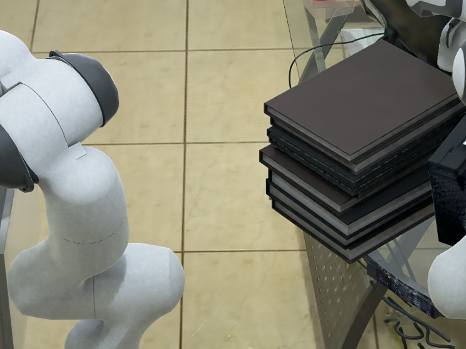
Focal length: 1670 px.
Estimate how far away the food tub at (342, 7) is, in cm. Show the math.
Physical size ≈ 11.4 cm
Edge pixels: (303, 4), (354, 8)
Size in pixels = sqrt((354 - 303)^2 + (8 - 4)^2) = 51 px
Distance from the camera = focal length * physical size / size in pixels = 1670 * 11.4 / 51 = 373.3 cm
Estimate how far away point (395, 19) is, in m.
3.26
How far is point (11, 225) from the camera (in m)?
2.74
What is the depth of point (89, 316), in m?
2.41
